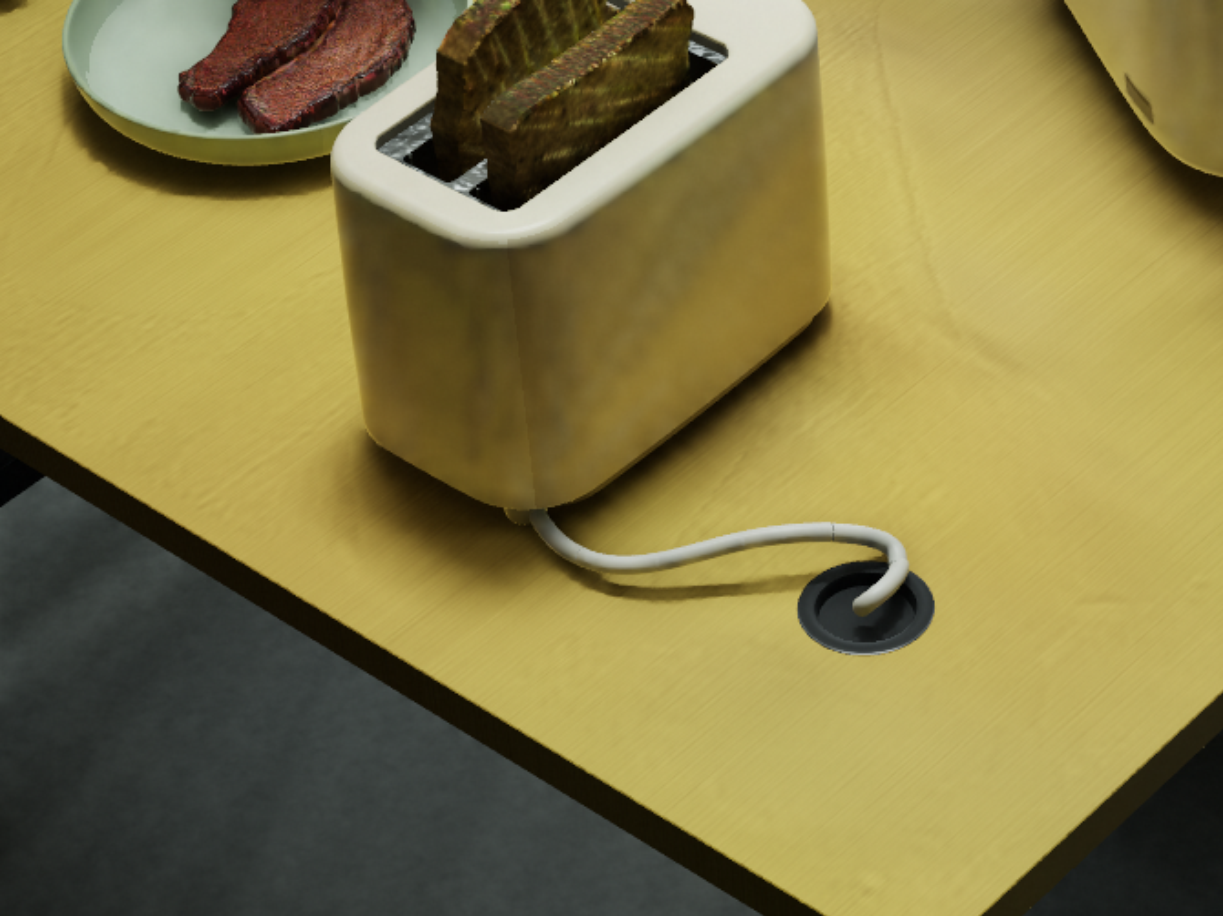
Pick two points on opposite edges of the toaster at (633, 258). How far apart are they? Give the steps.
Real size ≈ 23.1 cm
Endpoints: (346, 299), (830, 230)
Size in pixels = √((830 - 346)² + (299 - 230)²) = 489 px
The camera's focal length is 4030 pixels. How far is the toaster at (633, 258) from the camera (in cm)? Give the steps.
Distance from the camera = focal length × real size / size in pixels = 4030 × 23.1 / 489 = 190.4 cm
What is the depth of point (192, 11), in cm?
209.6
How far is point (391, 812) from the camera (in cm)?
269.1
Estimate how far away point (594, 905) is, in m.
2.618
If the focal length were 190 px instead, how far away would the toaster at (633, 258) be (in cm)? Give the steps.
Distance from the camera = focal length × real size / size in pixels = 190 × 23.1 / 489 = 9.0 cm
